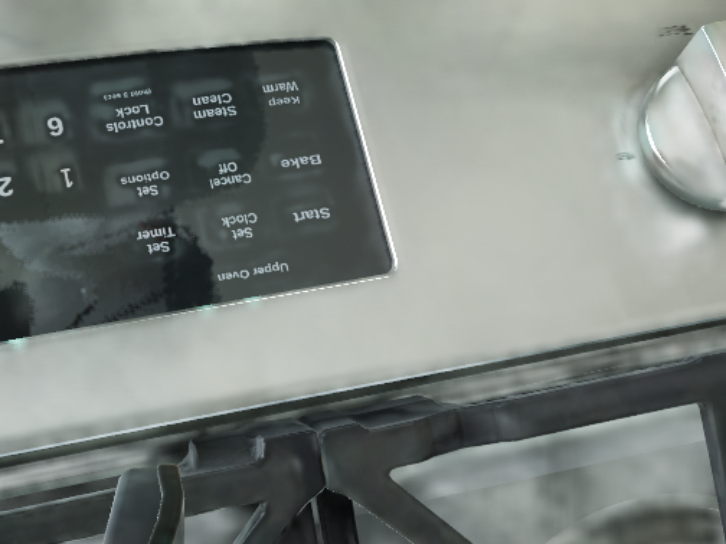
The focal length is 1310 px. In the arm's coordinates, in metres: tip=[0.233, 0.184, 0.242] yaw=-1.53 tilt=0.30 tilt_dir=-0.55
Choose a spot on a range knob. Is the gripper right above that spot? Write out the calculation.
Range knob: at (706, 150)
Going straight down, the gripper lands at: (228, 367)
Offset right in the image ≈ 0.153 m
Offset up in the image ≈ 0.066 m
Image right, in the arm's axes = (cos(yaw), sin(yaw)) = (cos(-1.53), sin(-1.53)) = (0.041, -0.999)
Image up, in the arm's axes = (-sin(yaw), cos(yaw)) = (0.999, 0.041)
Move = offset right × image right + offset up × image up = 0.153 × (0.041, -0.999) + 0.066 × (0.999, 0.041) = (0.072, -0.150) m
New position = tip + move = (0.233, 0.184) + (0.072, -0.150) = (0.305, 0.034) m
Length of the move = √(0.072² + (-0.150)²) = 0.166 m
Lined up (within 0.02 m)? 0.166 ≥ 0.02, so no
